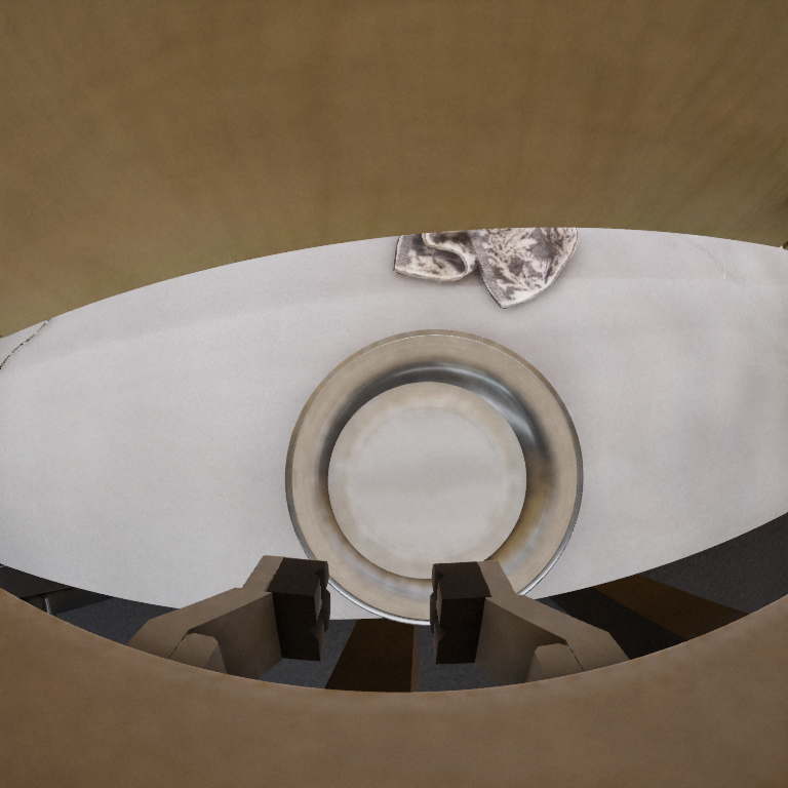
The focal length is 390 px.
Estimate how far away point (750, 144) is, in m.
0.070
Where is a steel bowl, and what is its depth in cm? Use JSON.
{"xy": [457, 366], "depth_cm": 43.5}
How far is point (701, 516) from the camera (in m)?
0.392
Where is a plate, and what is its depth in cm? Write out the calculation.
Location: (444, 475)
Edges: (332, 510), (521, 446)
Size in the image = sqrt((521 - 332)^2 + (510 - 446)^2) = 200 px
True size ≈ 22.4 cm
Distance from the camera = focal length * true size / size in the image = 390 * 22.4 / 200 = 43.7 cm
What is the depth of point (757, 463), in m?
0.397
